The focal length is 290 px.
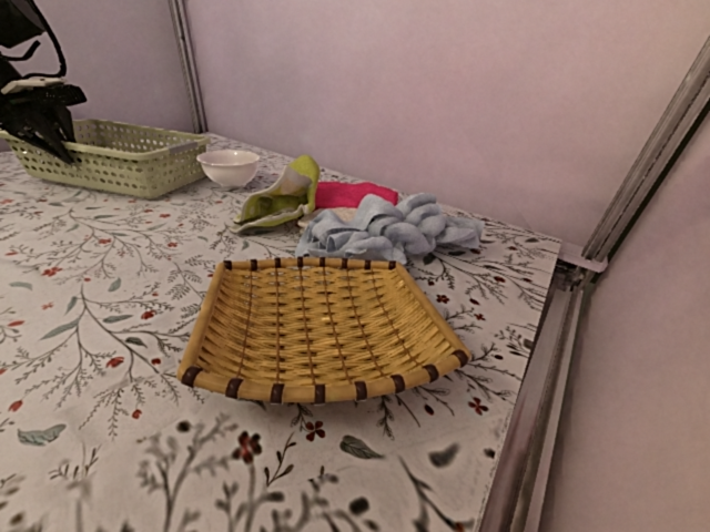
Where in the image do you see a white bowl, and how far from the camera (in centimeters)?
(234,167), 55.0 centimeters

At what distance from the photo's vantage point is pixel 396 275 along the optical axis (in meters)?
0.307

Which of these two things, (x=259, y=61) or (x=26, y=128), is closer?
(x=26, y=128)

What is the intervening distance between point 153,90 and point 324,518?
1.185 m

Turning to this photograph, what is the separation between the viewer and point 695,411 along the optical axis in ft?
0.475

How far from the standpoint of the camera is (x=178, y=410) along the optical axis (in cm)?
21.7

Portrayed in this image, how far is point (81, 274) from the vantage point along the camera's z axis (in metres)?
0.338

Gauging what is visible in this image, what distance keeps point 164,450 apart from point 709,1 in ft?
2.341

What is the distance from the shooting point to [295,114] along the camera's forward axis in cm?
79.8

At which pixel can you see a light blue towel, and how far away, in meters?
(409, 226), 0.373 meters

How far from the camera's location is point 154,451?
0.194m

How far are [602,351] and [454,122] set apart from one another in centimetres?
45.5

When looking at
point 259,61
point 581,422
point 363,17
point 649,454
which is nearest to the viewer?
point 649,454

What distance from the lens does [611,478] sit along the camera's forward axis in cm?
18.5

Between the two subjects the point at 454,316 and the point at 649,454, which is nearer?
the point at 649,454

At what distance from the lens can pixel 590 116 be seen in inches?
17.47

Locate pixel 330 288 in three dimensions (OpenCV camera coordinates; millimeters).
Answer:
(-27, 25, 319)

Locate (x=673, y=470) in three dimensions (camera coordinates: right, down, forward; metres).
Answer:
(0.153, 0.098, 0.139)

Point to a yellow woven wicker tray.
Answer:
[210, 361]

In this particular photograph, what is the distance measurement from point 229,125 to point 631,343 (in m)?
1.142

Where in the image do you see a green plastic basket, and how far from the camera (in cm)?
(152,173), 49.7 cm
